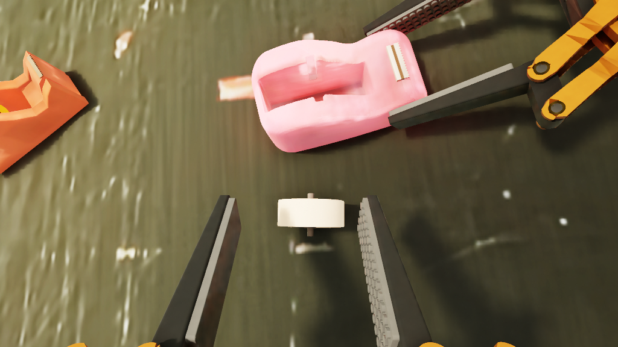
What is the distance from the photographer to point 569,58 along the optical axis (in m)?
0.132

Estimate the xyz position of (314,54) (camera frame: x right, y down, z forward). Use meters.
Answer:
(0.003, -0.067, 0.172)

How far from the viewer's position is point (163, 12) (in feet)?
0.801

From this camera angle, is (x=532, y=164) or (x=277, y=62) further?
(x=532, y=164)

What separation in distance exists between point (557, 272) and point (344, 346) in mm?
135

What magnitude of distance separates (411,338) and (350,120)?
117 mm

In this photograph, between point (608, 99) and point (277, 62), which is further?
point (608, 99)

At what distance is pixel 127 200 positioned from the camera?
22.3cm

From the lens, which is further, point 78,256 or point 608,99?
point 78,256

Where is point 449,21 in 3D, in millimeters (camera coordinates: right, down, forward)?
(98, -106, 215)

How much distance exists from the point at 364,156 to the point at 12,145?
255 millimetres

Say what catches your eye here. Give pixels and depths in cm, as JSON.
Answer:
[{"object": "orange tape dispenser", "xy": [19, 137], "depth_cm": 22.3}, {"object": "pink tape dispenser", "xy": [312, 78], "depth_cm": 19.3}, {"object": "white tape roll", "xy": [316, 215], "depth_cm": 16.7}]

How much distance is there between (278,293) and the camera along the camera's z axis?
20.1 cm

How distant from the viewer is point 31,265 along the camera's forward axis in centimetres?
22.5

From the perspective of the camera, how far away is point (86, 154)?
233 millimetres

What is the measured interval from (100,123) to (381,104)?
20.9 centimetres

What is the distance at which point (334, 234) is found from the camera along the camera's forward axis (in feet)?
0.664

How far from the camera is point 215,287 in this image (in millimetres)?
109
